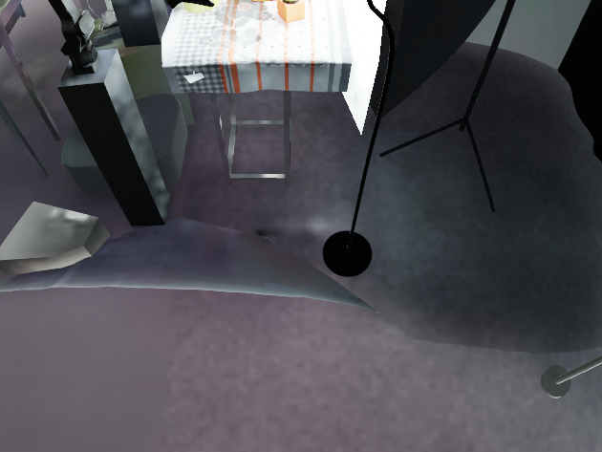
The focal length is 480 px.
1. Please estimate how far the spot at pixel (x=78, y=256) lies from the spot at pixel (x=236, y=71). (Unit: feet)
3.1 feet
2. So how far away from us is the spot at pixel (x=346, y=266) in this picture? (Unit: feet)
5.5 feet
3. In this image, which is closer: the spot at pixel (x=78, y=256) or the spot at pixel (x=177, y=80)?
the spot at pixel (x=177, y=80)
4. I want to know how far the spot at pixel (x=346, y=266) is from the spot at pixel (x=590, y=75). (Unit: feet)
5.3 feet
